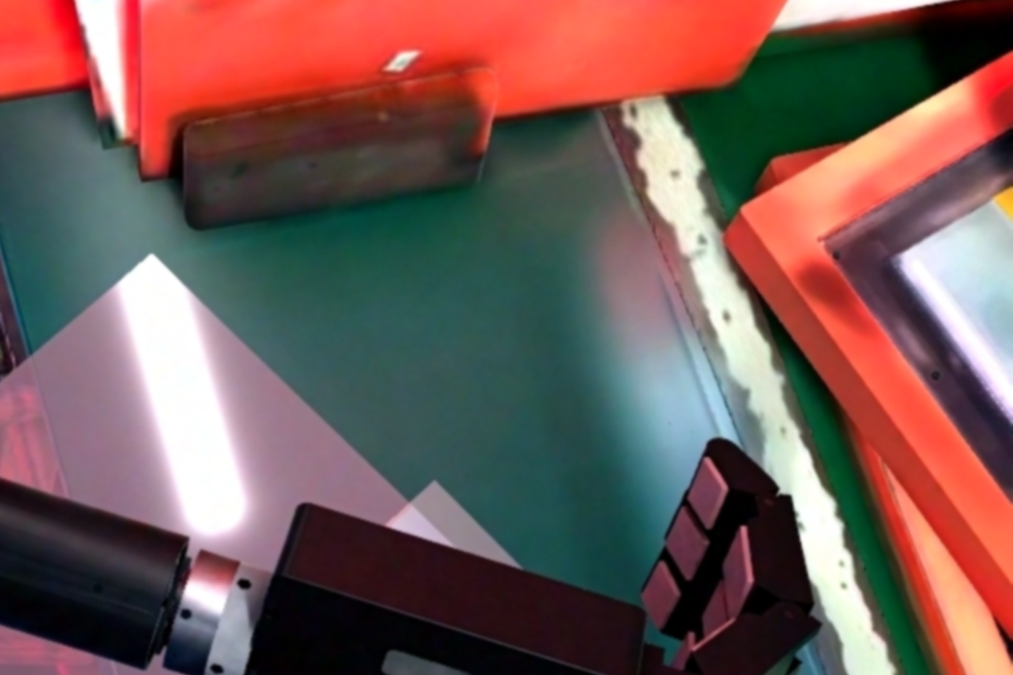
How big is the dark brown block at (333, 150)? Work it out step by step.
Real size: about 15.4 cm
Edges: (183, 175), (491, 124)
Size in pixels = sqrt((491 - 183)^2 + (175 - 124)^2) = 312 px
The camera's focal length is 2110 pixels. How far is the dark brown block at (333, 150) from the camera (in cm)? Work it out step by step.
Distance from the camera = focal length * real size / size in pixels = 2110 * 15.4 / 312 = 104.1 cm
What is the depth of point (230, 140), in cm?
100.6
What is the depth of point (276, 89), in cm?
100.9
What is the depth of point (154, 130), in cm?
101.8
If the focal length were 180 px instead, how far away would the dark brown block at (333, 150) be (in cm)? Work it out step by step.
Distance from the camera = focal length * real size / size in pixels = 180 * 15.4 / 312 = 8.9 cm
